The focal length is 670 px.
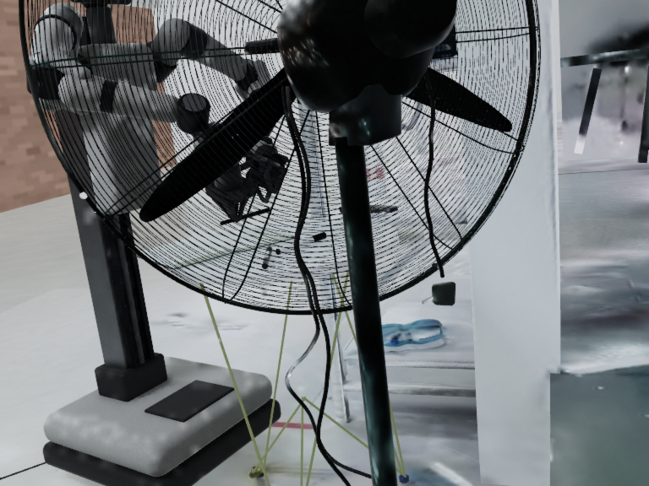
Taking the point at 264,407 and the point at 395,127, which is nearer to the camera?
the point at 395,127

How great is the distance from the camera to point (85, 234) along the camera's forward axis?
71.20 inches

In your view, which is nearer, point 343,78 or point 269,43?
point 343,78

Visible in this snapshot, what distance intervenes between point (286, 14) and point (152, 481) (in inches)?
47.84

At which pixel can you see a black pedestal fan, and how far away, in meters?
(370,68), 0.773 meters

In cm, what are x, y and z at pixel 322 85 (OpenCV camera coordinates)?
(-0.3, -19.5, 82.4)

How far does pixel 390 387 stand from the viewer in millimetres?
1940

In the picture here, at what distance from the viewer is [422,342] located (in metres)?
2.02

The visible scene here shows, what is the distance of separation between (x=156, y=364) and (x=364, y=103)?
4.468 feet

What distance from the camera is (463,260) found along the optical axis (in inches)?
115.27

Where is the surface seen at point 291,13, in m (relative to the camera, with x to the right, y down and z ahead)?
(-0.041, -0.285, 0.825)

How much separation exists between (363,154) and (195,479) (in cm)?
115.1

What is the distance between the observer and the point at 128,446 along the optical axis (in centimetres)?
163.8

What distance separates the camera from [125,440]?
1.66 m

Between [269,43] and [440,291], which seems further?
[440,291]

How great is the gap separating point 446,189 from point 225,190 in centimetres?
105.2

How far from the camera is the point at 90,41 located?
1.72 metres

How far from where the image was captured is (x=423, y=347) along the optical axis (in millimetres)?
2032
